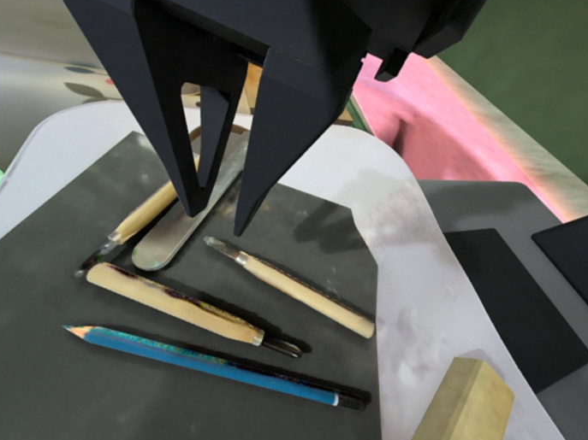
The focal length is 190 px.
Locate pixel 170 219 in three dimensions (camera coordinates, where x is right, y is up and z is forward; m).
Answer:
(-0.095, 0.000, 0.144)

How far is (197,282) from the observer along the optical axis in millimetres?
133

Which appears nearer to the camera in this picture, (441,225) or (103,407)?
(103,407)

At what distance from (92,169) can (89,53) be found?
0.222 meters

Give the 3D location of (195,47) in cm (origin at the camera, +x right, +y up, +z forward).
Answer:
(-3.1, 5.4, 6.0)

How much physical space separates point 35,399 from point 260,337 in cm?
10.8

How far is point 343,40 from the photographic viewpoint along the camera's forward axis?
0.128 ft

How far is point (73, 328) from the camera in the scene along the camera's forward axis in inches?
3.91

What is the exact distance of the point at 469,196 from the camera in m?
0.398

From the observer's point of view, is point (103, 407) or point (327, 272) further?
point (327, 272)

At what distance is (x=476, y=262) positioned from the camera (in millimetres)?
296

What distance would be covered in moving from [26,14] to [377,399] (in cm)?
58.1

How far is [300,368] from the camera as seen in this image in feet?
0.408

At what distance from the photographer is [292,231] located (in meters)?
0.174

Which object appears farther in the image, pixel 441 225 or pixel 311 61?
pixel 441 225

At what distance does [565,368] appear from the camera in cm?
24.5

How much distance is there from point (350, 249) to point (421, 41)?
0.503ft
